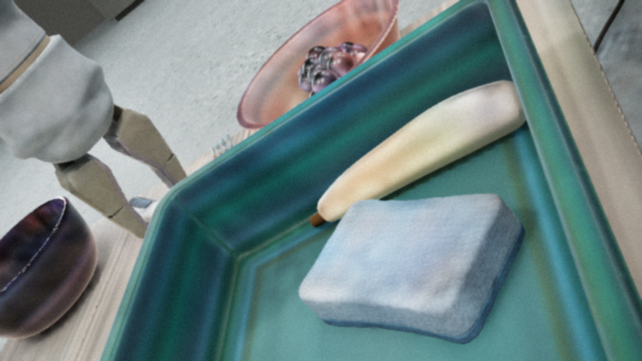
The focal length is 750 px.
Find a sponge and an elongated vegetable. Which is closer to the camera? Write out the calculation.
Sponge: pixel (456, 264), depth ≈ 33.8 cm
Elongated vegetable: pixel (379, 168), depth ≈ 44.6 cm
Compare the depths: 33.8 < 44.6
Answer: sponge
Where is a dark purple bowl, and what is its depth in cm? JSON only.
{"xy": [50, 242], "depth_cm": 63.3}
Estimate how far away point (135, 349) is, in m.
0.41
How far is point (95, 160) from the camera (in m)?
0.58
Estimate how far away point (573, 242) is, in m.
0.24
